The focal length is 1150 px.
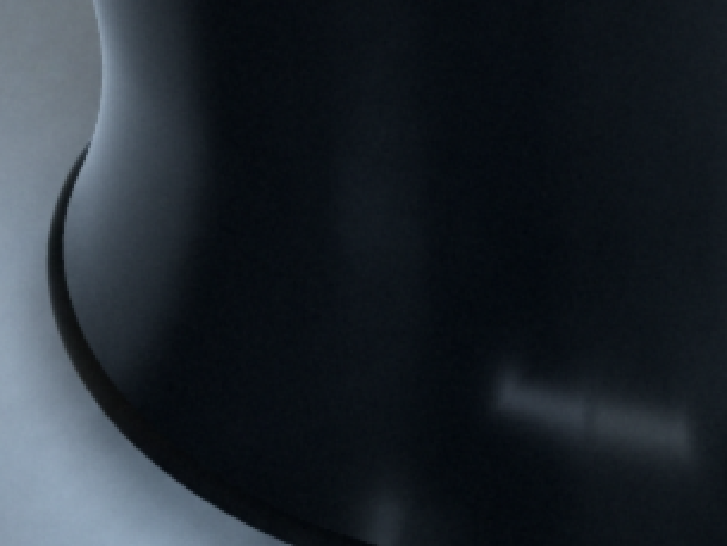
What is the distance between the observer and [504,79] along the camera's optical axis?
0.144m

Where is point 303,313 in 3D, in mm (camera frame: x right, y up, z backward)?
(-8, -6, -166)

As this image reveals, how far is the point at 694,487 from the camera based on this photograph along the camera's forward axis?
0.532 ft

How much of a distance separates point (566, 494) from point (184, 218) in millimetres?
70

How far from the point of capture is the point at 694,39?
144 mm

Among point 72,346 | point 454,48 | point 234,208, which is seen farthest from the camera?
point 72,346

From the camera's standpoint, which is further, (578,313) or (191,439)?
(191,439)

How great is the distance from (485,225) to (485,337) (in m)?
0.016

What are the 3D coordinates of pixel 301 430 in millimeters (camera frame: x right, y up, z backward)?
(-9, -23, -169)

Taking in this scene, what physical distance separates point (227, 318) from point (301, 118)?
0.117 ft

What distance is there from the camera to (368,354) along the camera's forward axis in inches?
6.42

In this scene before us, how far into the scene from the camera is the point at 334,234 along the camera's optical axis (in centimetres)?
15.9

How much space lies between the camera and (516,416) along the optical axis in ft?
0.525

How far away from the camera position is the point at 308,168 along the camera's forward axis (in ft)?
0.514

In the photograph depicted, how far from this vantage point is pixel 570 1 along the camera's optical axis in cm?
13.9

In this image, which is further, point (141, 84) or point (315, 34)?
point (141, 84)

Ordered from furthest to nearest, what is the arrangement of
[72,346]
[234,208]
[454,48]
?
[72,346], [234,208], [454,48]

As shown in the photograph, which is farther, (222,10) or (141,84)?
(141,84)

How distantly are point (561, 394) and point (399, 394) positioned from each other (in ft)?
0.075

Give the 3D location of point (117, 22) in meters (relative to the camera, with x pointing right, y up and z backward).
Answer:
(-0.036, 0.036, -0.175)

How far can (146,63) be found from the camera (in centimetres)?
17.1

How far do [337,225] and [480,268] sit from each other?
0.020 meters
